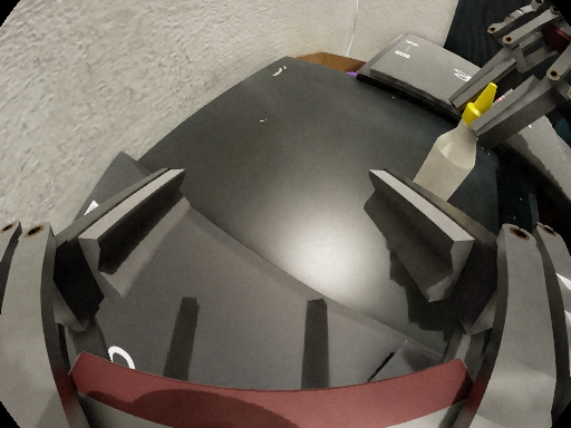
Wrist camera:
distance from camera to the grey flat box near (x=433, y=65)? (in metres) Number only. 0.403
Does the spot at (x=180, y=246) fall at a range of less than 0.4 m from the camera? yep
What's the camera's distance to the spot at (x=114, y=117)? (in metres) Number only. 0.232
